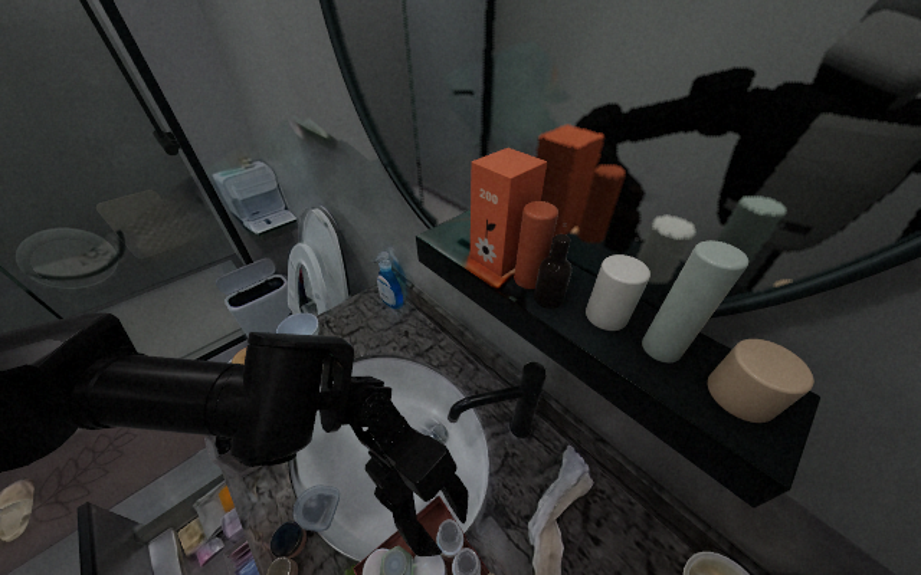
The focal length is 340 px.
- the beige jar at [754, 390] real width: 69 mm
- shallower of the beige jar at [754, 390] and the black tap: The beige jar
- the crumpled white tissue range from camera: 550 mm
